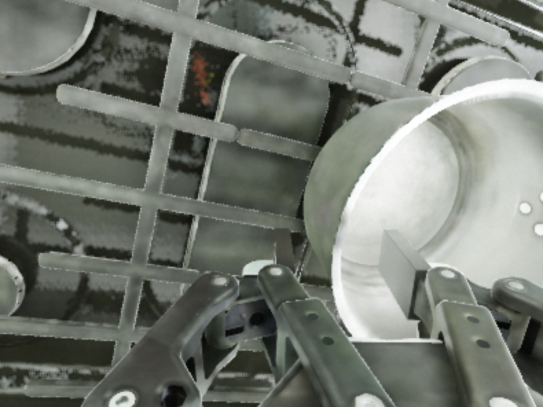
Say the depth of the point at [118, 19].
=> 23.0 centimeters
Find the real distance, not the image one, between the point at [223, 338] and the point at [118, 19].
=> 22.0 centimeters
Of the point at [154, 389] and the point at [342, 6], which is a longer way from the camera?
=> the point at [342, 6]
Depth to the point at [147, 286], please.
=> 29.6 centimeters
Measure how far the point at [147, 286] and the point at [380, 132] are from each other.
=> 22.6 centimeters
